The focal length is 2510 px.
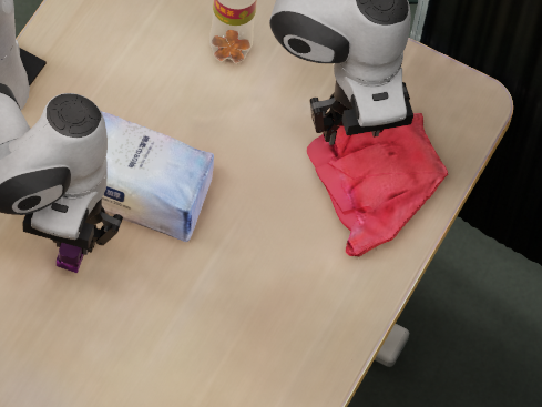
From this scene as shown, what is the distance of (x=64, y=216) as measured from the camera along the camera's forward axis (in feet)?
10.757

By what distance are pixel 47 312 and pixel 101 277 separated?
9.2cm

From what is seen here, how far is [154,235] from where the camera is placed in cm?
355.0

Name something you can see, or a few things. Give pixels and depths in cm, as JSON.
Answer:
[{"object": "clear bottle", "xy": [234, 29], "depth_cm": 360.6}]

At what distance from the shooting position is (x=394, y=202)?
3.568 metres

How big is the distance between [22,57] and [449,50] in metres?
0.649

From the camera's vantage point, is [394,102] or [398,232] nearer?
[394,102]

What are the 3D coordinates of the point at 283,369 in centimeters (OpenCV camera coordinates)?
(1.7, 22.9, 345.9)

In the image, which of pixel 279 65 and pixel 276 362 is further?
pixel 279 65

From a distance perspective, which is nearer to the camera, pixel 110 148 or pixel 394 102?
pixel 394 102

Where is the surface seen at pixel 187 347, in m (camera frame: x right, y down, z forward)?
(-0.115, 0.199, 3.467)

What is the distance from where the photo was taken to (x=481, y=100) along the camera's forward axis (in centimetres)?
369.5

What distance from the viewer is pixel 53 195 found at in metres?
3.218

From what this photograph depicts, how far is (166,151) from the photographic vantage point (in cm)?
353.9

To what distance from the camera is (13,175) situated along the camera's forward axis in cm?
317.3

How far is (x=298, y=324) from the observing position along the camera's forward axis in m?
3.495

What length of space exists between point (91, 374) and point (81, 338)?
0.183ft

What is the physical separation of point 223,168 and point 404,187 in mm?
262
